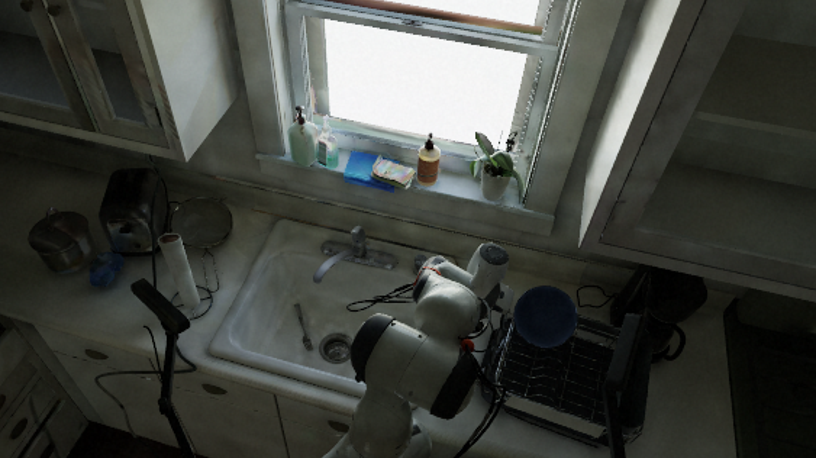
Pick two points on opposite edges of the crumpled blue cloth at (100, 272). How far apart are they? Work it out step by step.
True size ≈ 11.5 cm
Endpoints: (92, 285), (115, 253)
Apparent size = √((115 - 92)² + (285 - 253)²) = 39 px
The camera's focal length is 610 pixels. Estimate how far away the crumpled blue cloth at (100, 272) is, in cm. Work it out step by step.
Depth = focal length × true size / apparent size = 610 × 11.5 / 39 = 179.9 cm
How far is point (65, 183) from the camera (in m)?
2.196
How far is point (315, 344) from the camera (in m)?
1.994
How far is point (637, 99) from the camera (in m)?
1.134
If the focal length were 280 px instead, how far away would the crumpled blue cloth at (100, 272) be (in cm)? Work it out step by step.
Depth = focal length × true size / apparent size = 280 × 11.5 / 39 = 82.6 cm
